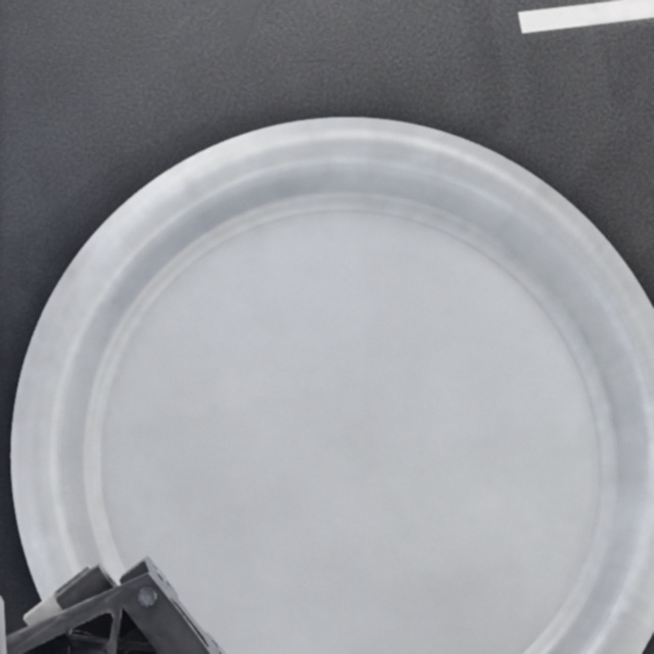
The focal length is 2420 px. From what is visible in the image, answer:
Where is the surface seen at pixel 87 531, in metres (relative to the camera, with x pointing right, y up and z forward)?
(-0.089, -0.076, 0.902)

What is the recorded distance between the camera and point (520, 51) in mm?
972

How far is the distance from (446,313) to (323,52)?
0.373 feet

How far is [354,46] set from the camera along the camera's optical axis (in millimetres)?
959

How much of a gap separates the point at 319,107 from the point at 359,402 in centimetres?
11.7

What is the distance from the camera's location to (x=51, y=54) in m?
0.94

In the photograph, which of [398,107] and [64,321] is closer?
[64,321]

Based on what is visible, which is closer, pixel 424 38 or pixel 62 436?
pixel 62 436

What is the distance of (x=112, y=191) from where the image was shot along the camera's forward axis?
931mm

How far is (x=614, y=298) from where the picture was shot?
944 millimetres

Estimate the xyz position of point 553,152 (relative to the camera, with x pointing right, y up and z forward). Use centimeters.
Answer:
(9.0, 7.0, 96.8)

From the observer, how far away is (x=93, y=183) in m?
0.93

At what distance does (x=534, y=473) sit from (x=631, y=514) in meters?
0.04

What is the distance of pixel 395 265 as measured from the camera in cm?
94.7

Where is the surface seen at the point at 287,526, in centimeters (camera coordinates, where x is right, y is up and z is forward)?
(-1.5, -7.6, 92.2)

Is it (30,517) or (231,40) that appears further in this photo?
(231,40)

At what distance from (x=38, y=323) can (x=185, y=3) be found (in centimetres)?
14.4

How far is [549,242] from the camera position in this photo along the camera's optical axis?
3.098 ft

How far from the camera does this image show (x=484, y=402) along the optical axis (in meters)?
0.94

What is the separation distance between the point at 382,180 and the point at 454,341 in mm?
69
